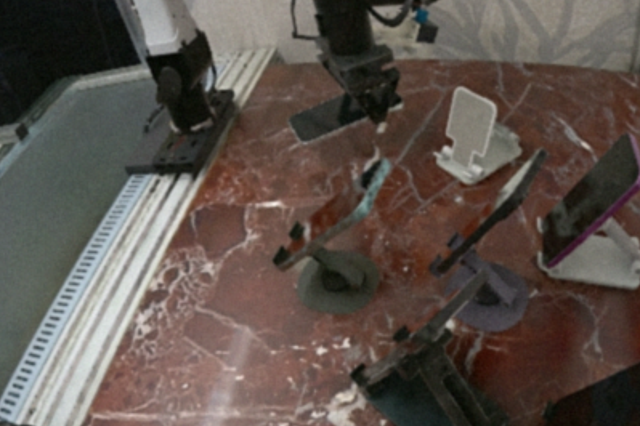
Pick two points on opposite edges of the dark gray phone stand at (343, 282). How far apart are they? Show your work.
True size ≈ 8.1 cm
Edge pixels: (300, 276), (375, 288)
Size in pixels = √((375 − 300)² + (288 − 276)²) = 76 px
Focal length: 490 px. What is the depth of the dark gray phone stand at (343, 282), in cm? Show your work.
Depth = focal length × true size ÷ size in pixels = 490 × 8.1 ÷ 76 = 52.2 cm
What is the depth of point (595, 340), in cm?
38.0
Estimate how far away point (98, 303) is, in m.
0.57
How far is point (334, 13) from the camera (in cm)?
48.0
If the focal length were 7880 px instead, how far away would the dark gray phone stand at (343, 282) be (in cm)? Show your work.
Depth = focal length × true size ÷ size in pixels = 7880 × 8.1 ÷ 76 = 839.8 cm
